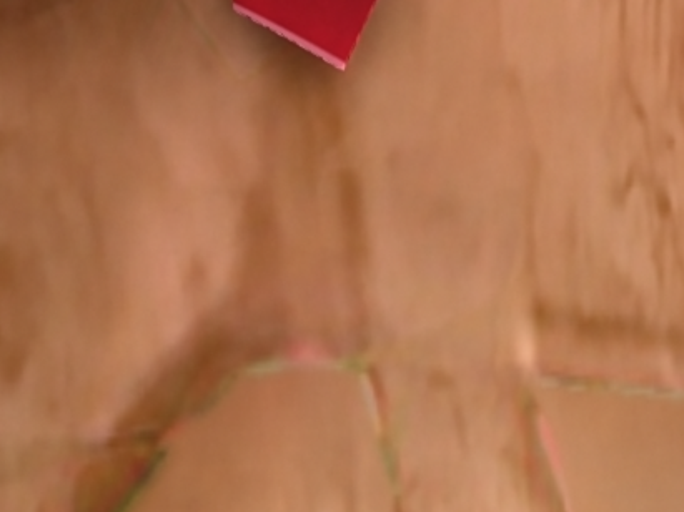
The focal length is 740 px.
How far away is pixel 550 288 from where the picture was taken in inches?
4.78

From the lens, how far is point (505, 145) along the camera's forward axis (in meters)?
0.127

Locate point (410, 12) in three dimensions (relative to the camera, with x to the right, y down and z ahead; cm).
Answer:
(1.3, -4.0, 13.3)

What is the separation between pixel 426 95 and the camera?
0.130 m

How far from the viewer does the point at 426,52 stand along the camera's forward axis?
0.132m

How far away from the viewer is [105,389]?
0.436 ft

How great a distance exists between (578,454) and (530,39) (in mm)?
71

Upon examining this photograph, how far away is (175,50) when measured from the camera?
140 millimetres

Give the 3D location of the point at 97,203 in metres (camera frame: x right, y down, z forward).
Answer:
(-0.040, -0.008, 0.138)

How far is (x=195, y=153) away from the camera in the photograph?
136mm

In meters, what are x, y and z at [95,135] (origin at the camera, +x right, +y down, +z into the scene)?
(-0.040, -0.019, 0.140)

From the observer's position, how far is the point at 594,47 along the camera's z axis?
12.6cm

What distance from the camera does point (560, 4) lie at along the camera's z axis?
0.129 metres
